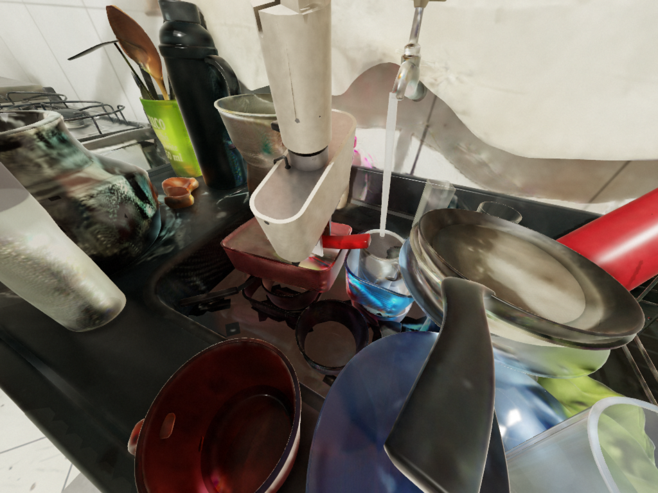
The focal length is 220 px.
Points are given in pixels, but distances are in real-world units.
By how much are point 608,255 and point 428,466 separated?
1.147 ft

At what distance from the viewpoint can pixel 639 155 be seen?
0.863 ft

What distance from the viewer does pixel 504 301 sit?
0.172 metres

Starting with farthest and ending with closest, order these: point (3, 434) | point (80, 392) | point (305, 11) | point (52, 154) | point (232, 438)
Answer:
1. point (3, 434)
2. point (52, 154)
3. point (80, 392)
4. point (232, 438)
5. point (305, 11)

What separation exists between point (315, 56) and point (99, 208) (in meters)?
0.341

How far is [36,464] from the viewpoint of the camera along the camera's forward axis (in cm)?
72.5

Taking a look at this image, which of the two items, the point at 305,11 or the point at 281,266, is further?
the point at 281,266

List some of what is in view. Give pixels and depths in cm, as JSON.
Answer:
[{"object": "red handled utensil", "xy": [351, 241], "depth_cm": 29.6}, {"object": "black thermos", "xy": [199, 63], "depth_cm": 39.1}, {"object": "round container", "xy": [297, 303], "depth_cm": 39.2}, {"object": "wire dish rack", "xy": [642, 350], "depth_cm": 22.0}, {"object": "dark red mug", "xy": [247, 402], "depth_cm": 21.8}, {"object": "frying pan", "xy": [564, 290], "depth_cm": 23.6}]

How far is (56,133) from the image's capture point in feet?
0.846

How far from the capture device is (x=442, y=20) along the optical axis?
0.969 feet

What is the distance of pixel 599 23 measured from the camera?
24.7 cm

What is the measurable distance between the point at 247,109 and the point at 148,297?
37.1cm

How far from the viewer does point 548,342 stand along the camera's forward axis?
176mm

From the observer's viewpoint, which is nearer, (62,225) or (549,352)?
(549,352)

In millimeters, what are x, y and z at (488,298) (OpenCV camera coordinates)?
(131, 43, 180)

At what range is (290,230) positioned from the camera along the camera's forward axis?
0.592 feet

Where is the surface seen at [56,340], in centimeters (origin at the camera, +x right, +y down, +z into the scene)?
(-31.7, 11.0, 25.5)

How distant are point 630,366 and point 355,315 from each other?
0.344 meters
